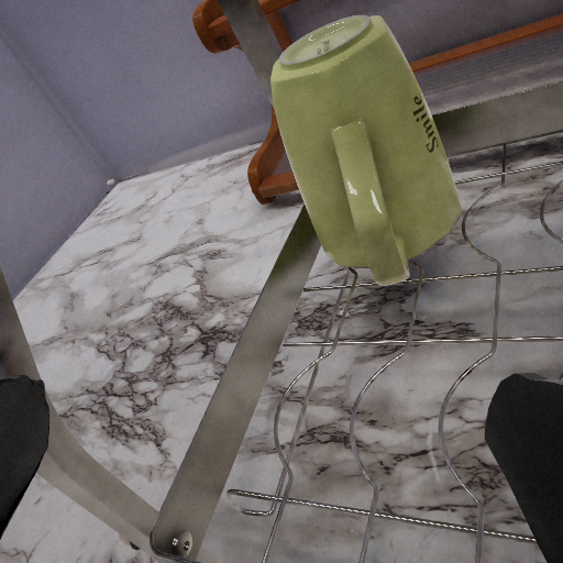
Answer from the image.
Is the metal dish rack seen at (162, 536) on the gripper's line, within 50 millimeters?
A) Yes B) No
B) No
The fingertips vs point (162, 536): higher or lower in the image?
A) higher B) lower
A) higher
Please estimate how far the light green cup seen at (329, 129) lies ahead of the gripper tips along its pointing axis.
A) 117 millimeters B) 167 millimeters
B) 167 millimeters
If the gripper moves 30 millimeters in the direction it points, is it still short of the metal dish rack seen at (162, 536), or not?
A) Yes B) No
A) Yes
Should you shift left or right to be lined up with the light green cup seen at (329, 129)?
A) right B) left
A) right
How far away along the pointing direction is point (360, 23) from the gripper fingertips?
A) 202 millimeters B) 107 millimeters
A) 202 millimeters
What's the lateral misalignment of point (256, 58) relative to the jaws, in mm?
left by 13 millimeters
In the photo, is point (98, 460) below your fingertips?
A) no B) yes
B) yes
